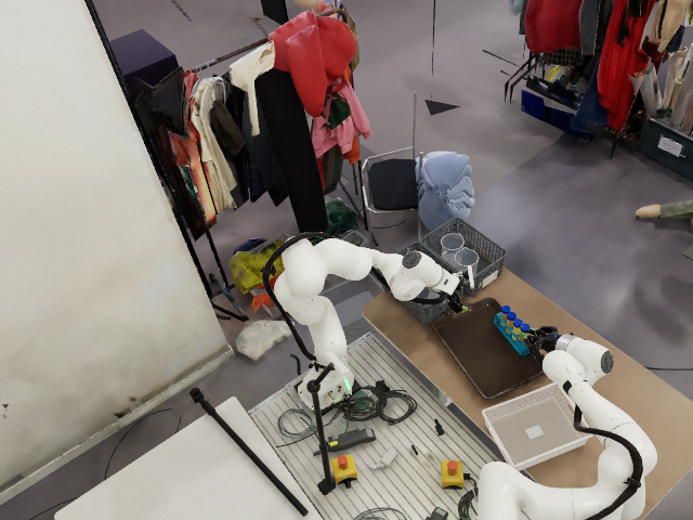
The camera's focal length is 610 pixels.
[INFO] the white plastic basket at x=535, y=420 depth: 6.8 feet
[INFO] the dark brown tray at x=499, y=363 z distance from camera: 7.3 feet
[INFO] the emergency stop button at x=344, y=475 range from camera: 6.8 feet
